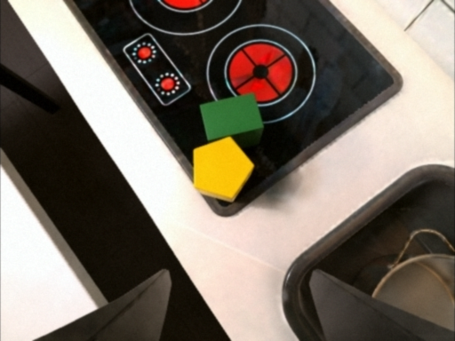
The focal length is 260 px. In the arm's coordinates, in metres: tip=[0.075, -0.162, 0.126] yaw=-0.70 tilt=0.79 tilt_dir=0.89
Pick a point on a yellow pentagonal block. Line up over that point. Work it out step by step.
Yellow pentagonal block: pixel (214, 179)
Going straight down, the gripper lands at: (237, 254)
Error right in the picture: about -0.015 m
Error up in the picture: about 0.050 m
Picture right, in the arm's axes = (cos(yaw), sin(yaw)) = (cos(-0.70), sin(-0.70)) = (0.765, -0.644)
Picture up, in the arm's axes = (-sin(yaw), cos(yaw)) = (0.644, 0.765)
Move = error right * picture right + error up * picture up = -0.015 * (0.765, -0.644) + 0.050 * (0.644, 0.765) = (0.021, 0.048) m
Goal = tip + move = (0.075, -0.162) + (0.021, 0.048) = (0.096, -0.114) m
Length of the move = sqrt(0.021^2 + 0.048^2) = 0.052 m
Lined up before moving (within 0.02 m)? 0.052 >= 0.02, so no
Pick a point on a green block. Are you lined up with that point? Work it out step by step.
Green block: pixel (250, 125)
Going straight down, the gripper lands at: (237, 254)
Error right in the picture: about 0.008 m
Error up in the picture: about 0.087 m
Picture right, in the arm's axes = (cos(yaw), sin(yaw)) = (cos(-0.70), sin(-0.70)) = (0.765, -0.644)
Picture up, in the arm's axes = (-sin(yaw), cos(yaw)) = (0.644, 0.765)
Move = error right * picture right + error up * picture up = 0.008 * (0.765, -0.644) + 0.087 * (0.644, 0.765) = (0.062, 0.061) m
Goal = tip + move = (0.075, -0.162) + (0.062, 0.061) = (0.137, -0.101) m
Length of the move = sqrt(0.062^2 + 0.061^2) = 0.087 m
Lined up (within 0.02 m)? 0.087 >= 0.02, so no
